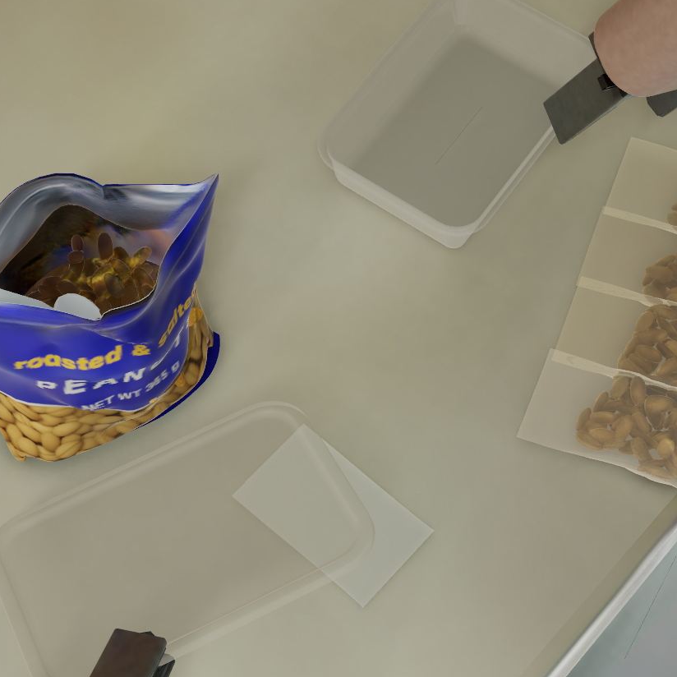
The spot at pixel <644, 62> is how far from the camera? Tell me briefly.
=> Estimated at 82.2 cm.
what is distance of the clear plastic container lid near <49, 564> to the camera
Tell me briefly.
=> 82.9 cm, roughly.
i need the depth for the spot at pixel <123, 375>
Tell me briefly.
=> 88.2 cm or so.
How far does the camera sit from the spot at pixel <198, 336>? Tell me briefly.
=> About 97.5 cm.
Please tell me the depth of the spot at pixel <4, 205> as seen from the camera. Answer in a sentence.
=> That's 84.0 cm.
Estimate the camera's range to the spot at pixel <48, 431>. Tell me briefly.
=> Approximately 93.6 cm.
